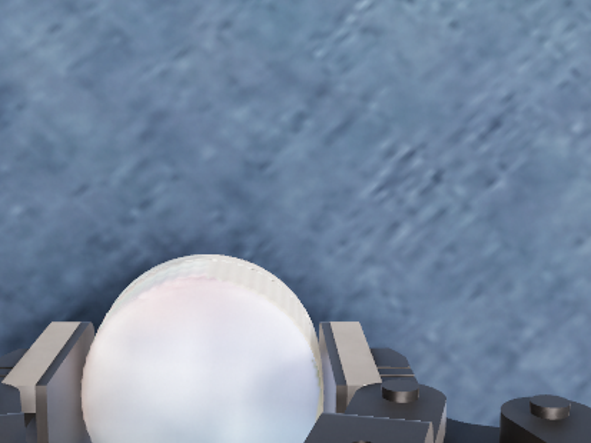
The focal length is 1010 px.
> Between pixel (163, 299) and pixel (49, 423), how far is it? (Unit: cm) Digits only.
2.9
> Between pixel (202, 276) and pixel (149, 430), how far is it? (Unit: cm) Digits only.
2.7
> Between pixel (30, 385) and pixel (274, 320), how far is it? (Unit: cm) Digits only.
4.1
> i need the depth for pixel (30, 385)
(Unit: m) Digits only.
0.138
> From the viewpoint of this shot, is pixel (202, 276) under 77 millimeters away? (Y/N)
N.
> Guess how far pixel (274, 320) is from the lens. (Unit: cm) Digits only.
16.1
